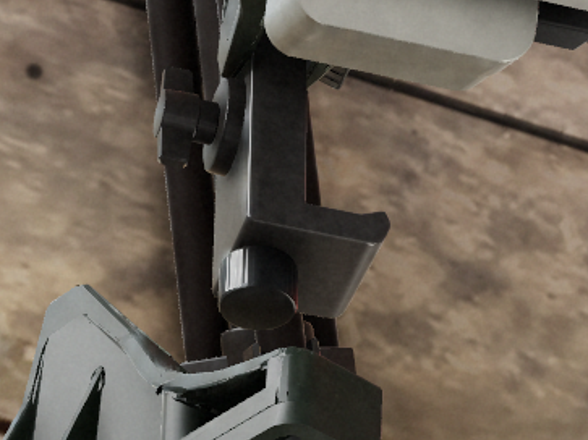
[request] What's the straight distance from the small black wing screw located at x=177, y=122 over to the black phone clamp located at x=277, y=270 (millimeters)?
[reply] Measured in 3D, the distance from the small black wing screw located at x=177, y=122 to the black phone clamp located at x=277, y=270 is 47 mm.
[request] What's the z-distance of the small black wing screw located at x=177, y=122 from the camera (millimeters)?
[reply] The distance between the lens and the small black wing screw located at x=177, y=122 is 525 mm.
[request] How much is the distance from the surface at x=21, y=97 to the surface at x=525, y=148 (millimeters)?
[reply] The distance of the surface at x=21, y=97 from the surface at x=525, y=148 is about 169 mm.
